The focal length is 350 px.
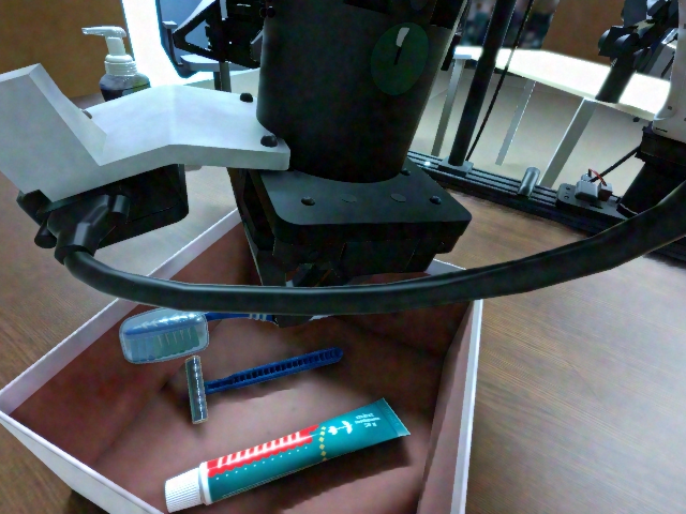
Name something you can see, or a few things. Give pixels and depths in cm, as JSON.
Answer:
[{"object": "blue razor", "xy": [331, 354], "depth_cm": 27.6}]

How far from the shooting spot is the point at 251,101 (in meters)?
0.128

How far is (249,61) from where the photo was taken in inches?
17.08

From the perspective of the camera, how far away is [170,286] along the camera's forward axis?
66mm

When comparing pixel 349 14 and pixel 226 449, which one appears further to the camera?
pixel 226 449

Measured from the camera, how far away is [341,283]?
16.5 cm

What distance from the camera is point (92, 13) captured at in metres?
0.718

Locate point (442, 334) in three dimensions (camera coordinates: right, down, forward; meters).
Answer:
(0.077, 0.061, 0.279)

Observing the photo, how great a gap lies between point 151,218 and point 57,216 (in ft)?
0.088

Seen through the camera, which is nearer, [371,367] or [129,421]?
[129,421]

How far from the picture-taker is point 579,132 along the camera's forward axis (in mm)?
1378

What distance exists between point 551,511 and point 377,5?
0.275 metres

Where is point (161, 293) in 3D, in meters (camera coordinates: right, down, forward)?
(-0.035, 0.007, 0.066)

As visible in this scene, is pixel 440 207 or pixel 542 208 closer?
pixel 440 207

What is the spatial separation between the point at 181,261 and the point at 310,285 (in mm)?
97

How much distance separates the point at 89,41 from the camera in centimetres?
73.2

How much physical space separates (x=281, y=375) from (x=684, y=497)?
269mm

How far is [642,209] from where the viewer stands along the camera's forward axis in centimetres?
44.6
